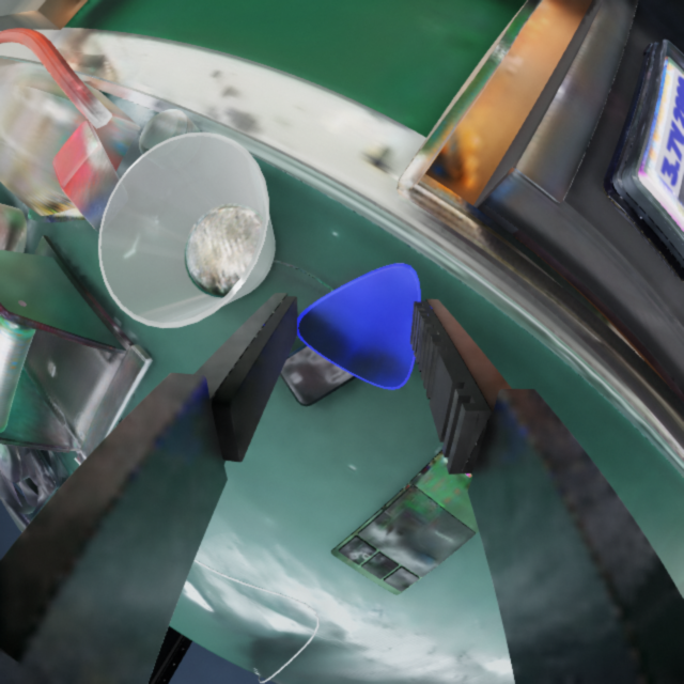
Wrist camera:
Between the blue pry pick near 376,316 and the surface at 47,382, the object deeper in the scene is the surface at 47,382.
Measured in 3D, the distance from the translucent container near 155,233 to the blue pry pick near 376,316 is 11.9 cm.
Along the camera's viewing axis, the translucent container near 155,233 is 14.3 cm out.
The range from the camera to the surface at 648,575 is 1.5 cm.
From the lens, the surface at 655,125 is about 6.7 cm away.
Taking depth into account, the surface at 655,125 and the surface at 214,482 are 16.1 cm apart.
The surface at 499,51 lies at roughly 10.4 cm from the camera.
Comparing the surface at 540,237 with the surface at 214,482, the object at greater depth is the surface at 540,237.
